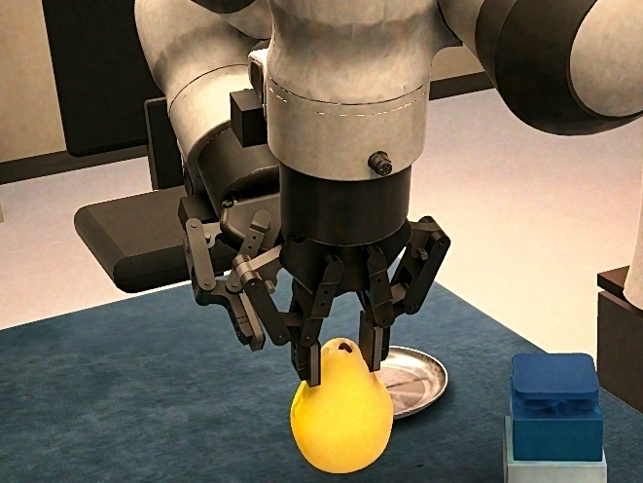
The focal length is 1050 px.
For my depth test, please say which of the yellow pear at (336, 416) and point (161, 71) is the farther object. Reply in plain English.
point (161, 71)
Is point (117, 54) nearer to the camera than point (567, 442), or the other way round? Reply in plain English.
Point (567, 442) is the nearer one.
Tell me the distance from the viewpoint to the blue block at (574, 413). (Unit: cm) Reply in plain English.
Depth: 75.1 cm.
